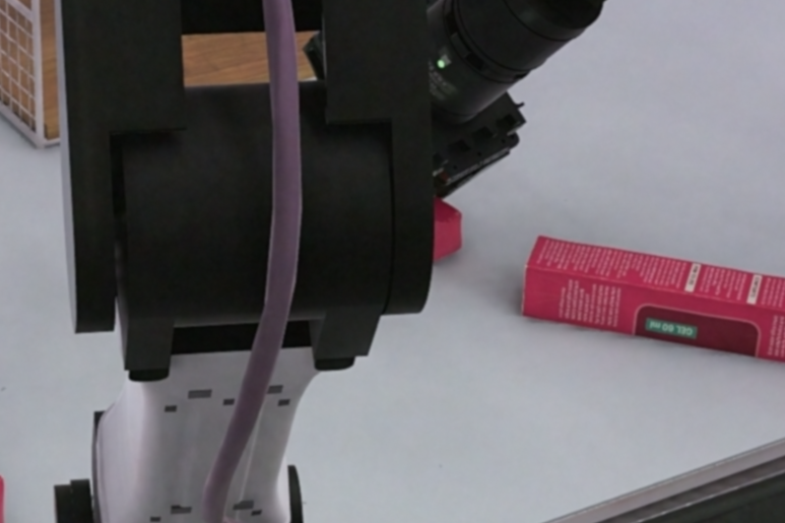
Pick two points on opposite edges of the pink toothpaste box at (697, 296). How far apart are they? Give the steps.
Real span ≈ 4.4 cm
Edges: (689, 346), (703, 264)
Apparent span = √((703 − 689)² + (346 − 264)²) = 83 px
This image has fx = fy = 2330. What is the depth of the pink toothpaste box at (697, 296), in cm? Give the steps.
Distance from the camera = focal length × real span ÷ apparent span = 2330 × 4.4 ÷ 83 = 123.5 cm
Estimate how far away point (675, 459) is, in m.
1.110
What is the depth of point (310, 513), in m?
1.063
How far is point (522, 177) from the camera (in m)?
1.348
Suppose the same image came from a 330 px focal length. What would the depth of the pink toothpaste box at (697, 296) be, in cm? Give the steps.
Distance from the camera = focal length × real span ÷ apparent span = 330 × 4.4 ÷ 83 = 17.5 cm
